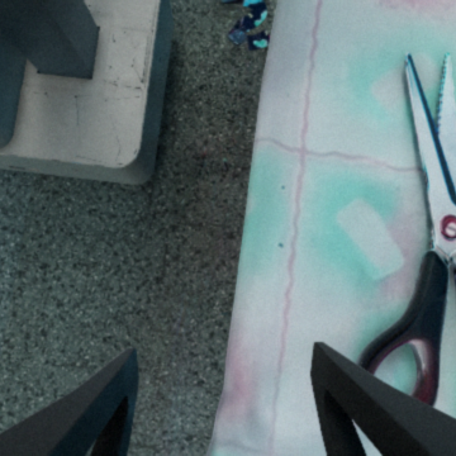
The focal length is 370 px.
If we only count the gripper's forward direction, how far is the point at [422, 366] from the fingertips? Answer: About 45 millimetres along the axis.
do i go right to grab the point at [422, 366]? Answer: yes
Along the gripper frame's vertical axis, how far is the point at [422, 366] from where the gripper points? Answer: You'd move 41 millimetres down.
